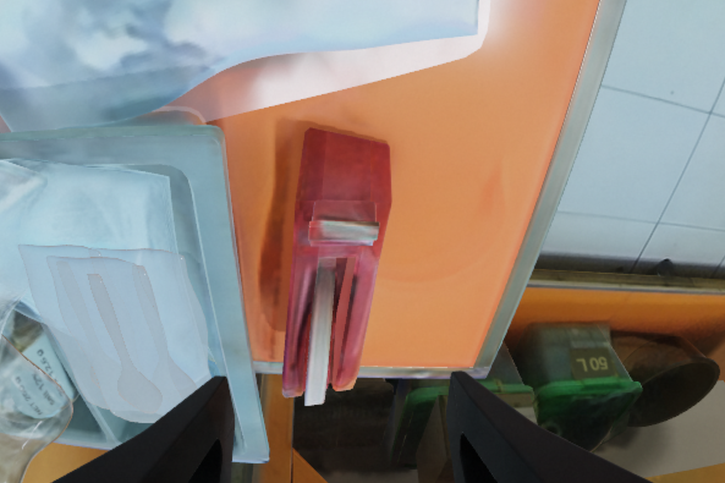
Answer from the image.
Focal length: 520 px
Query: Is the point at <98, 443> less than 150 millimeters from the gripper's fingertips?
Options: No | Yes
Result: No
Query: How should the jaws travel relative to themselves to get to the point at <5, 106>?
Options: left by 178 millimeters, then down by 54 millimeters, then forward by 152 millimeters | right by 178 millimeters, then up by 54 millimeters, then forward by 152 millimeters | right by 178 millimeters, then down by 54 millimeters, then forward by 152 millimeters | left by 178 millimeters, then up by 54 millimeters, then forward by 152 millimeters
Result: left by 178 millimeters, then up by 54 millimeters, then forward by 152 millimeters
Query: Should you shift left or right to be lined up with the clear wrapped spoon at <86, 305>?
Options: right | left
Result: left
Query: The clear wrapped spoon at <86, 305> — depth?
Options: 91 millimeters | 194 millimeters
Result: 194 millimeters
Query: Estimate the distance between the camera and the red tape dispenser at <328, 220>.
Options: 439 millimeters | 250 millimeters
Result: 250 millimeters
